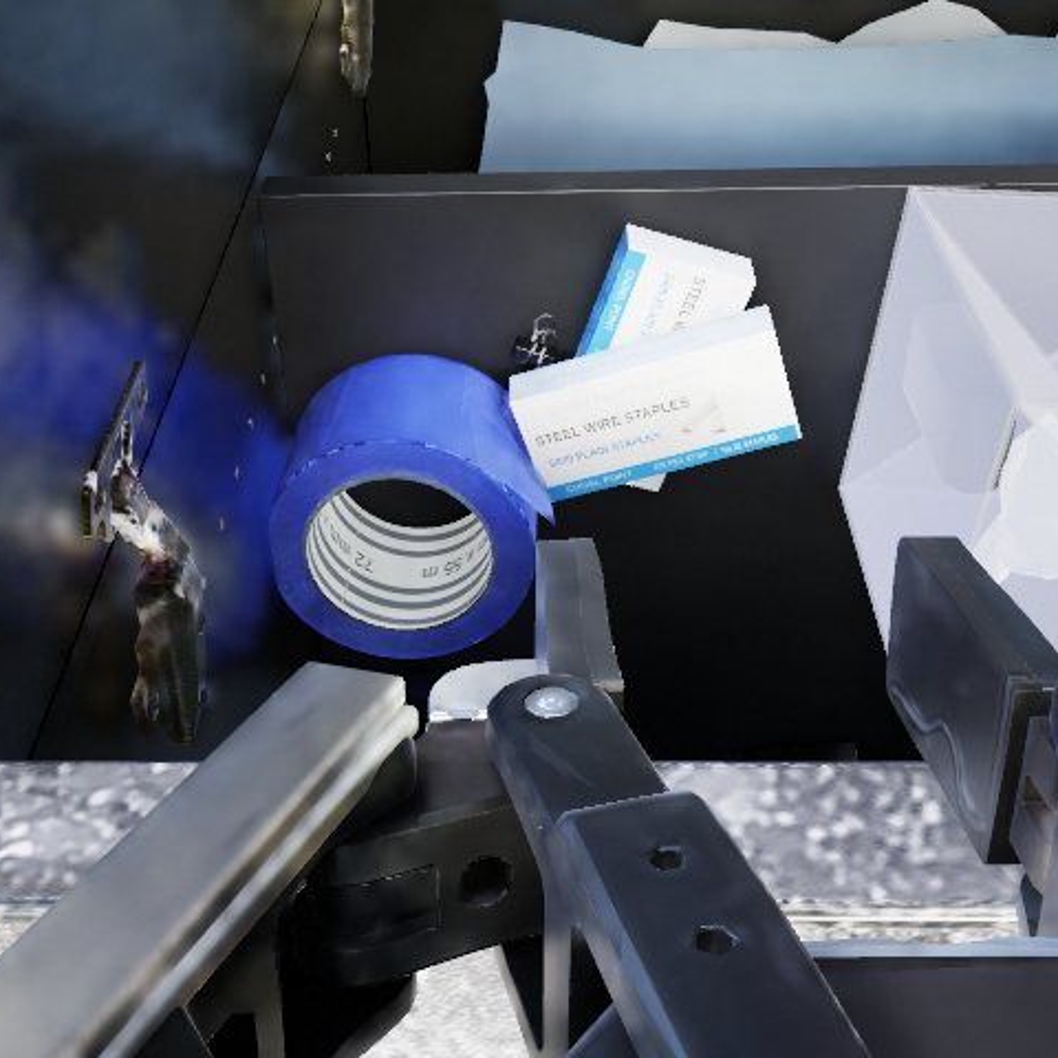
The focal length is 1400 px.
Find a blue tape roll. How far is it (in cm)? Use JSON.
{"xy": [450, 578], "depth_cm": 63.2}
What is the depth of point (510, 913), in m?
0.125
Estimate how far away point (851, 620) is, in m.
0.702
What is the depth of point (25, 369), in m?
0.266
